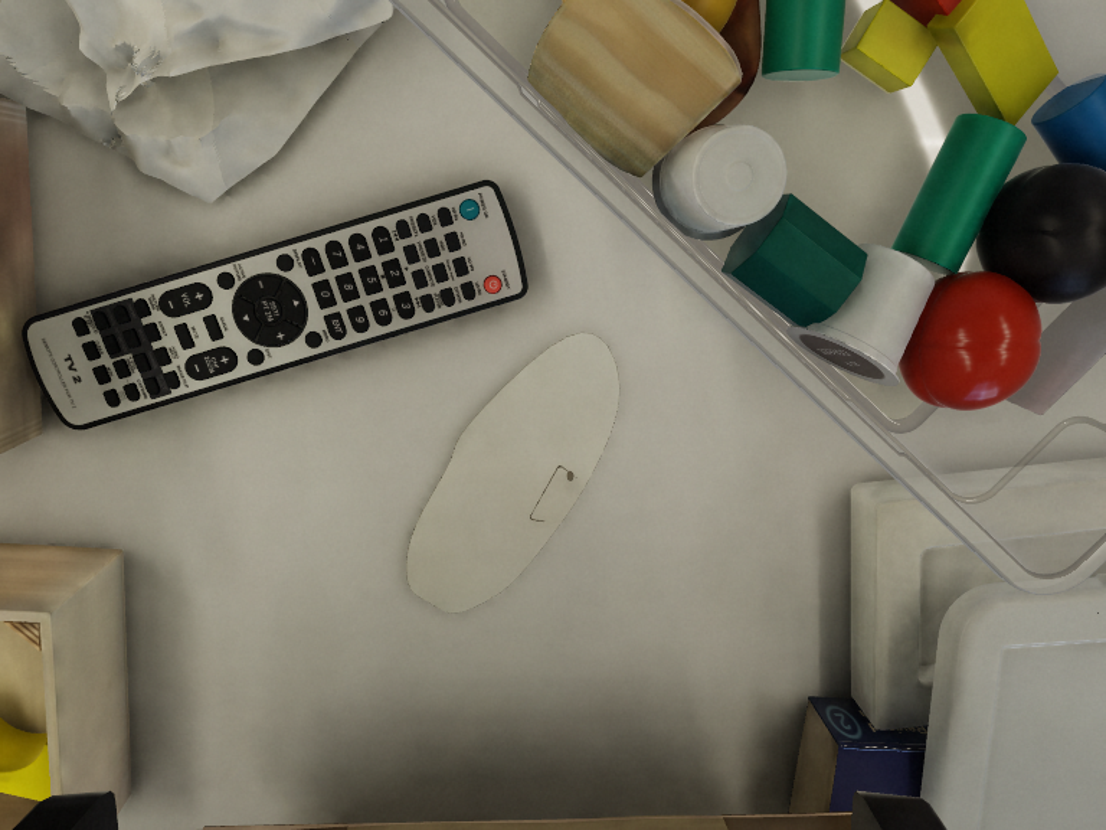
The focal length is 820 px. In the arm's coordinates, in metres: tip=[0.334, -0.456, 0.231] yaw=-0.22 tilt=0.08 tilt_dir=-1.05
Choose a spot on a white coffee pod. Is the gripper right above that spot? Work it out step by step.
White coffee pod: pixel (735, 169)
Spot straight below the gripper: (500, 383)
Error right in the picture ~ 0.089 m
Error up in the picture ~ 0.091 m
Picture right, in the arm's axes = (cos(yaw), sin(yaw)) = (cos(-0.22), sin(-0.22)) = (0.976, -0.218)
Picture up, in the arm's axes = (-sin(yaw), cos(yaw)) = (0.218, 0.976)
Move = error right * picture right + error up * picture up = 0.089 * (0.976, -0.218) + 0.091 * (0.218, 0.976) = (0.107, 0.069) m
New position = tip + move = (0.334, -0.456) + (0.107, 0.069) = (0.441, -0.387) m
Distance to move = sqrt(0.107**2 + 0.069**2) = 0.127 m
Lined up (within 0.02 m)? 0.127 >= 0.02, so no
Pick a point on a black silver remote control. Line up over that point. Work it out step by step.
Black silver remote control: pixel (447, 248)
Spot straight below the gripper: (500, 383)
Error right in the picture ~ -0.021 m
Error up in the picture ~ 0.061 m
Picture right, in the arm's axes = (cos(yaw), sin(yaw)) = (cos(-0.22), sin(-0.22)) = (0.976, -0.218)
Picture up, in the arm's axes = (-sin(yaw), cos(yaw)) = (0.218, 0.976)
Move = error right * picture right + error up * picture up = -0.021 * (0.976, -0.218) + 0.061 * (0.218, 0.976) = (-0.007, 0.064) m
New position = tip + move = (0.334, -0.456) + (-0.007, 0.064) = (0.327, -0.392) m
Distance to move = sqrt((-0.007)**2 + 0.064**2) = 0.064 m
Lined up before moving (within 0.02 m)? 0.064 >= 0.02, so no
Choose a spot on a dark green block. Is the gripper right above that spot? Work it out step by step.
Dark green block: pixel (815, 286)
Spot straight below the gripper: (500, 383)
Error right in the picture ~ 0.126 m
Error up in the picture ~ 0.047 m
Picture right, in the arm's axes = (cos(yaw), sin(yaw)) = (cos(-0.22), sin(-0.22)) = (0.976, -0.218)
Picture up, in the arm's axes = (-sin(yaw), cos(yaw)) = (0.218, 0.976)
Move = error right * picture right + error up * picture up = 0.126 * (0.976, -0.218) + 0.047 * (0.218, 0.976) = (0.133, 0.018) m
New position = tip + move = (0.334, -0.456) + (0.133, 0.018) = (0.467, -0.438) m
Distance to move = sqrt(0.133**2 + 0.018**2) = 0.134 m
Lined up (within 0.02 m)? 0.134 >= 0.02, so no
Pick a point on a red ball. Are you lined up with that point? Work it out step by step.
Red ball: pixel (979, 356)
Spot straight below the gripper: (500, 383)
Error right in the picture ~ 0.189 m
Error up in the picture ~ 0.019 m
Picture right, in the arm's axes = (cos(yaw), sin(yaw)) = (cos(-0.22), sin(-0.22)) = (0.976, -0.218)
Picture up, in the arm's axes = (-sin(yaw), cos(yaw)) = (0.218, 0.976)
Move = error right * picture right + error up * picture up = 0.189 * (0.976, -0.218) + 0.019 * (0.218, 0.976) = (0.189, -0.023) m
New position = tip + move = (0.334, -0.456) + (0.189, -0.023) = (0.523, -0.479) m
Distance to move = sqrt(0.189**2 + (-0.023)**2) = 0.190 m
Lined up (within 0.02 m)? 0.190 >= 0.02, so no
